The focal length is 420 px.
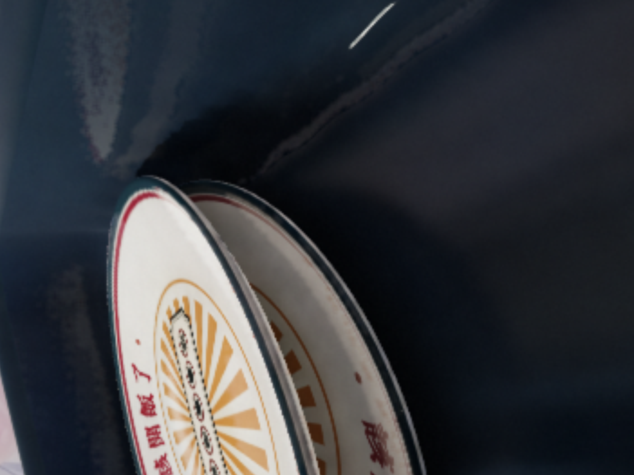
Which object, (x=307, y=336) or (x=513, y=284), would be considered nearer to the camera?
(x=513, y=284)

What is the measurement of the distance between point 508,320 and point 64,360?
0.222 m

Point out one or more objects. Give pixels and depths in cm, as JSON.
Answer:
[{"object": "white plate", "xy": [186, 430], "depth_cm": 16.4}]

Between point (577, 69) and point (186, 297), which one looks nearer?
point (577, 69)

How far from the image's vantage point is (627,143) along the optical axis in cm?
7.4

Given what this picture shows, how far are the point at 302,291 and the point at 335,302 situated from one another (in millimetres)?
20

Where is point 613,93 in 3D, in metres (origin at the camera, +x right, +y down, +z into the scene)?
(0.048, -0.021, 0.075)

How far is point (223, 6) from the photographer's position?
0.317ft

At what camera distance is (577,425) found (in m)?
0.077

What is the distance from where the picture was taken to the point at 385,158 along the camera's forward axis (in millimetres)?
108

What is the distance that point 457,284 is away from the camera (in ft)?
0.310

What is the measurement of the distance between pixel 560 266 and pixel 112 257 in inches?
6.60

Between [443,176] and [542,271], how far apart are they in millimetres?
29

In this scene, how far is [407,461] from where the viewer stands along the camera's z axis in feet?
0.274

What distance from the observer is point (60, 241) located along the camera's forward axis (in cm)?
20.4

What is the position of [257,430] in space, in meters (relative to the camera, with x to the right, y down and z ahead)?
(-0.018, 0.057, 0.111)

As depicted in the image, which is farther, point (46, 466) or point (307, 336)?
point (46, 466)

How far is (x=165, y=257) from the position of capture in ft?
0.503
